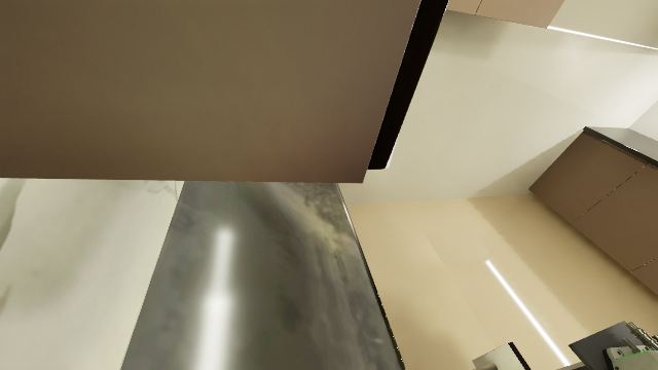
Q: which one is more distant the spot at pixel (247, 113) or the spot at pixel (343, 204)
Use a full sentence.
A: Comparing the spot at pixel (343, 204) and the spot at pixel (247, 113), the more distant object is the spot at pixel (343, 204).
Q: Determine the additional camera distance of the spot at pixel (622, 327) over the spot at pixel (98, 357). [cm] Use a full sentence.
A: The spot at pixel (622, 327) sits deeper in the scene than the spot at pixel (98, 357), by 25.6 centimetres.
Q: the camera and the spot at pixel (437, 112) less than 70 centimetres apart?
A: No
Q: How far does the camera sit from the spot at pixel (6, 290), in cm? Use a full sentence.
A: The distance from the camera to the spot at pixel (6, 290) is 26.2 centimetres.
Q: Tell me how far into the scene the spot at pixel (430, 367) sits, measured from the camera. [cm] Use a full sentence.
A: From the viewpoint of this photo, the spot at pixel (430, 367) is 124.1 centimetres away.
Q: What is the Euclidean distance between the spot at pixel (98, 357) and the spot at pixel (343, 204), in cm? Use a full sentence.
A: From the spot at pixel (98, 357) to the spot at pixel (343, 204) it is 69.8 centimetres.
